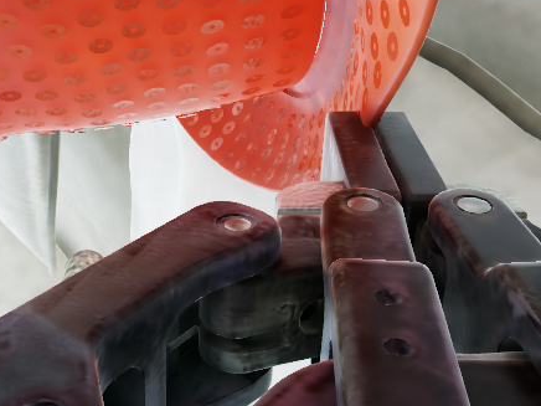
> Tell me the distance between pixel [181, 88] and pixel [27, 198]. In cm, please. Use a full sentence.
The 3D distance between pixel [181, 88] and pixel [27, 198] comes to 44.0 cm.
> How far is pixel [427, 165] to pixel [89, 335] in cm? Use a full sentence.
The distance separating pixel [427, 165] and pixel [89, 335] is roughly 7.0 cm.
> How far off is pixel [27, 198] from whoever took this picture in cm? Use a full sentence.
Pixel [27, 198] is at a depth of 60.5 cm.
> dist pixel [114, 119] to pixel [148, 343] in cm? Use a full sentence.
Measured point to point, pixel [114, 119] and pixel [148, 343] are 11.1 cm apart.
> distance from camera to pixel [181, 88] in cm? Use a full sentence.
The depth at pixel [181, 88] is 19.1 cm.
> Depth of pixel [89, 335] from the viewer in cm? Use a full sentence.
The depth at pixel [89, 335] is 9.4 cm.
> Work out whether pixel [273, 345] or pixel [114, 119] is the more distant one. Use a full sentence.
Comparing how far pixel [273, 345] and pixel [114, 119] are from the camera, the farther is pixel [114, 119].
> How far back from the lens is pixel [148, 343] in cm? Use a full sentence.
From the look of it, pixel [148, 343] is 10.3 cm from the camera.
